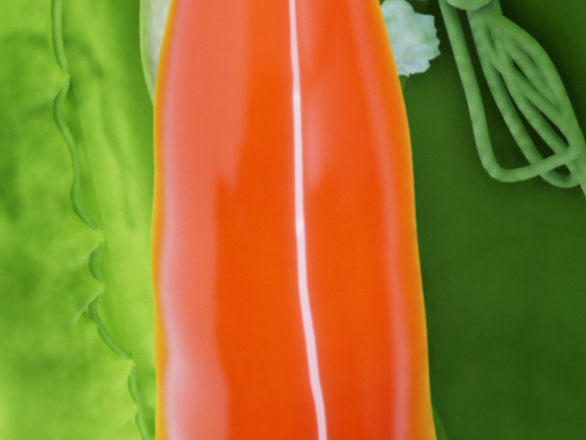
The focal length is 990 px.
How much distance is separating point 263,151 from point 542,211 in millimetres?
160

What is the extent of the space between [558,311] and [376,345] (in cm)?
16.1

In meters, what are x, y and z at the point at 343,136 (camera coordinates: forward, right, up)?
(0.076, 0.004, 0.006)

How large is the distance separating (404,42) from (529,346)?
0.282 feet

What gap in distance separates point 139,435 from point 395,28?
0.122 m

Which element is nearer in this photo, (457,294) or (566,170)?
(566,170)

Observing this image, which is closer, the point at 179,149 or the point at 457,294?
the point at 179,149

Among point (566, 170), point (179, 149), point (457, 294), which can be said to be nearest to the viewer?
point (179, 149)

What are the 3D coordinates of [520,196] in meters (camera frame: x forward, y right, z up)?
(0.223, 0.051, 0.005)

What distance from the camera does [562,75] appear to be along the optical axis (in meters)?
0.207

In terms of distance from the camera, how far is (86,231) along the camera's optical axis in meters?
0.220

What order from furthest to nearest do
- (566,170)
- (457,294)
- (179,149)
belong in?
1. (457,294)
2. (566,170)
3. (179,149)

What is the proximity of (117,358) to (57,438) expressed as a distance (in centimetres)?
2.3

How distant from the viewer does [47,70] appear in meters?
0.202

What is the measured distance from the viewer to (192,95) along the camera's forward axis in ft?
0.247

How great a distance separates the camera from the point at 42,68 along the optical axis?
20.1 cm

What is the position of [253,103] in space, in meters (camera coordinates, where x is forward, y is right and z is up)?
(0.073, -0.003, 0.009)

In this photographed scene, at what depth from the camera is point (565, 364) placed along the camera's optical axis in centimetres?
24.3

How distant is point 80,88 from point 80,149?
0.59 inches

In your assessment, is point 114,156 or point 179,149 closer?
point 179,149

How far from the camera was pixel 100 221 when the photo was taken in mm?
253

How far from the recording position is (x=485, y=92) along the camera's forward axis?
213mm

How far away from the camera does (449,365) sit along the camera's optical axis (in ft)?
0.826
